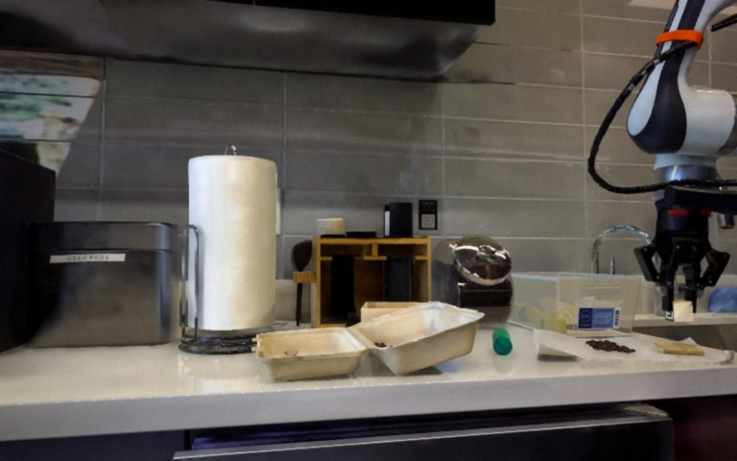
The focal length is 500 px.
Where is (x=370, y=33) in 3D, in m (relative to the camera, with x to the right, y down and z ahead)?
(0.005, -0.398, 1.019)

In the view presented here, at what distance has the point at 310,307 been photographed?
1.182m

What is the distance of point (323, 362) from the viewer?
0.626 meters

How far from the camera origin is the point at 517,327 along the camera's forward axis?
3.642ft

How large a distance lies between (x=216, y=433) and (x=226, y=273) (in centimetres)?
28.1

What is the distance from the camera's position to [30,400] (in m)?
0.544

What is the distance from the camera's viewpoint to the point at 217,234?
811 mm

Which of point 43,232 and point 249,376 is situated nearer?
point 249,376

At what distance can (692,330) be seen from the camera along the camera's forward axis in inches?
50.08

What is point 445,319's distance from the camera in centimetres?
80.2

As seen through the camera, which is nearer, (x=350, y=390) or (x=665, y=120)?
(x=350, y=390)

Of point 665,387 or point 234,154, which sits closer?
point 665,387

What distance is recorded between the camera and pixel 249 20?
96.4cm

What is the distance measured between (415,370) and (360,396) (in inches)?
3.42

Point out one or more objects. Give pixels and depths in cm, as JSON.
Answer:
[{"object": "black bin", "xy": [105, 294], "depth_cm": 86.8}, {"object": "white paper sheet", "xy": [577, 347], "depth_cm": 85.4}, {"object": "letter cube", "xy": [682, 307], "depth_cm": 79.0}, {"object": "paper towel roll", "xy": [233, 183], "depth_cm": 81.9}, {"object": "takeout clamshell container", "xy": [320, 349], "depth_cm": 81.7}, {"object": "blue cloth", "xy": [719, 305], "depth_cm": 137.8}]

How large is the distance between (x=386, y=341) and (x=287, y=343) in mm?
164

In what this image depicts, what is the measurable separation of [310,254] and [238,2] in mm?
514

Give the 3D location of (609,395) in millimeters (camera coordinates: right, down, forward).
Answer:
(321, 219, 670)
